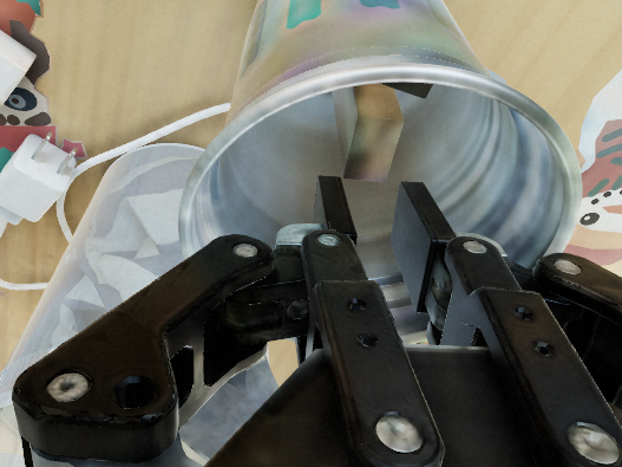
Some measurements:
Query: I'm about to grab the white charger. How wide is it? Round it.
Result: 3 centimeters
Query: For the log: distance between the white cable seen at (175,128) and the white charger seen at (43,169)? Round it.
Result: Estimated: 7 centimeters.
Query: Let me know the depth of the white cable seen at (175,128). Round it.
Result: 25 centimeters from the camera.
